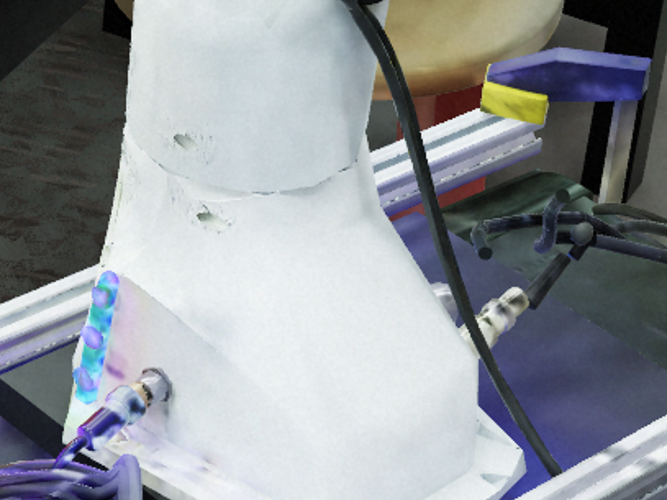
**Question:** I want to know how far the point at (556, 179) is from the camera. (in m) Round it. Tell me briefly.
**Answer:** I'd estimate 1.9 metres.

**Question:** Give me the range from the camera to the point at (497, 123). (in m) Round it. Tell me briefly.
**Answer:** That's 1.9 metres.

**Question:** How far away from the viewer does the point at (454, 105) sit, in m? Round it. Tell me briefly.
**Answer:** Close to 2.4 metres.

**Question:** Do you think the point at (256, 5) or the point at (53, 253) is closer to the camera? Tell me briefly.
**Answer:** The point at (256, 5), I think.

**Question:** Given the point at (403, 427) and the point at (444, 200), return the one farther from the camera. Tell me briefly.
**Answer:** That would be the point at (444, 200).

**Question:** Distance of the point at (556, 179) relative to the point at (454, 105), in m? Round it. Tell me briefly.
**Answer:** They're about 0.5 metres apart.

